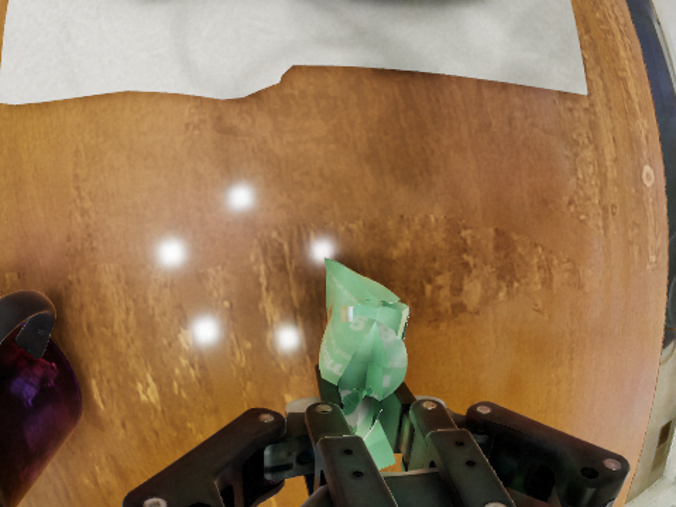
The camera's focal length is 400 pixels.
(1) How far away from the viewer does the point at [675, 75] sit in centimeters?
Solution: Around 112.0 centimetres
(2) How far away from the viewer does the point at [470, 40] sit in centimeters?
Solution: Around 18.8 centimetres
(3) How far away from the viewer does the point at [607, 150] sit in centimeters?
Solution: Around 21.3 centimetres
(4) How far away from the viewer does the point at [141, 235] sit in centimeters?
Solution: Around 17.9 centimetres
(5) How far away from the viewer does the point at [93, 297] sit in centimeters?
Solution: Around 17.9 centimetres
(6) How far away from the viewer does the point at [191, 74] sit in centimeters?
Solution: Around 17.0 centimetres
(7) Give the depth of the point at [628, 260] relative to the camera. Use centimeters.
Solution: Around 22.7 centimetres
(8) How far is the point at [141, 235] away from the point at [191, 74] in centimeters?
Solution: Around 8.3 centimetres
